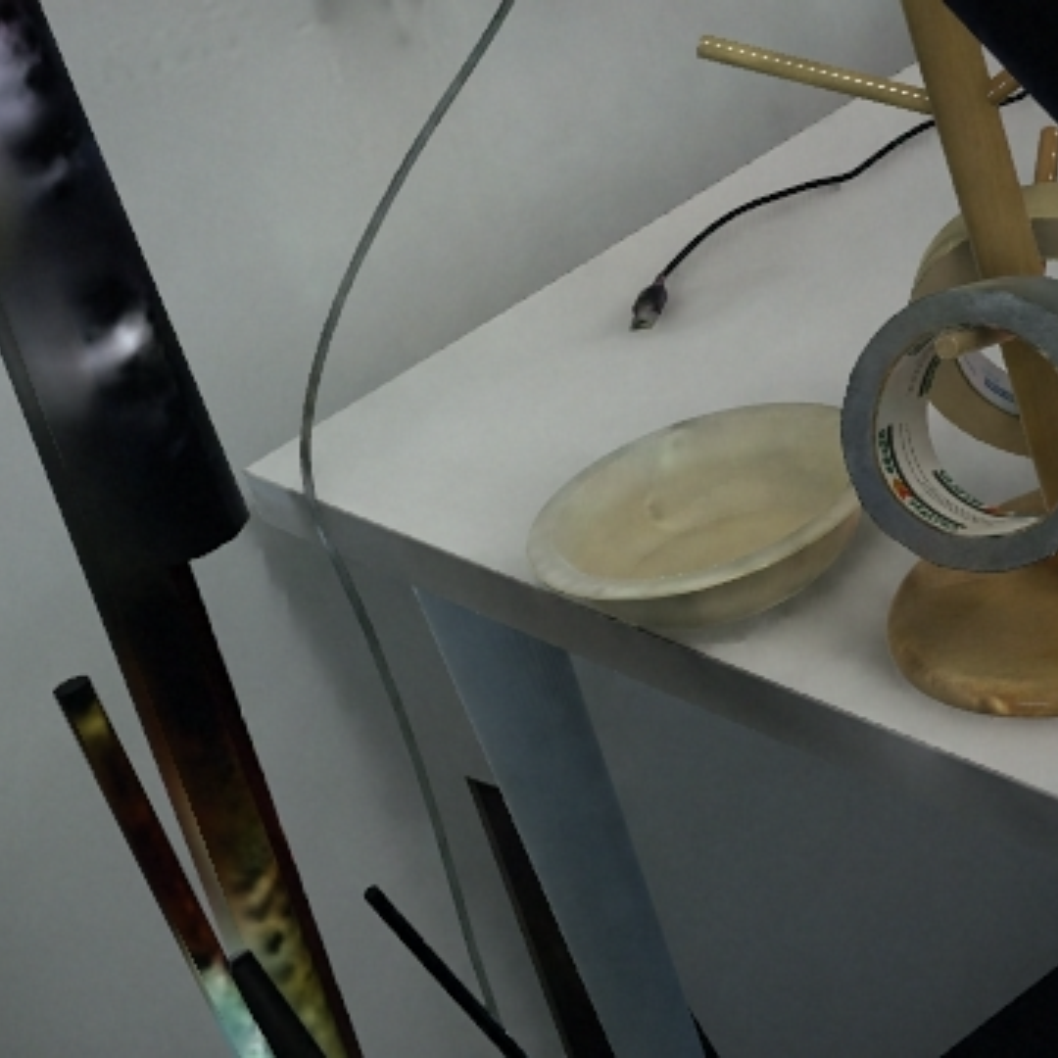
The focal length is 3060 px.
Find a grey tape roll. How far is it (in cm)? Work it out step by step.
Position in the image: (891, 407)
Endpoints: (993, 279), (993, 573)
Size in the image = 573 - 279 = 294 px
True size ≈ 10.5 cm
Distance = focal length · true size / size in the image = 3060 · 10.5 / 294 = 109.3 cm
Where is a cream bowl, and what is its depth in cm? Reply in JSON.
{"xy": [709, 545], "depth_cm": 135.1}
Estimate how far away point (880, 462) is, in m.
1.12
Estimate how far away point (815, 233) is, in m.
1.61
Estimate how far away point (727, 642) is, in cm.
127.4
